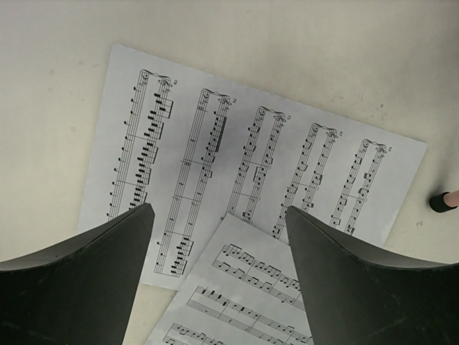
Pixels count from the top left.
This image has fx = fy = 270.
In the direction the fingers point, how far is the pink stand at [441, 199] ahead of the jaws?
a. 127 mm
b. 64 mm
b
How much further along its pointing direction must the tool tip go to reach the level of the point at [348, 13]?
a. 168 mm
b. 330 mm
a
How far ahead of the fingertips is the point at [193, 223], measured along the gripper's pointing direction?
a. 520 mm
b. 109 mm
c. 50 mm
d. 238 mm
c
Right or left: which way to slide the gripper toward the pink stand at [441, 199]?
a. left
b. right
b
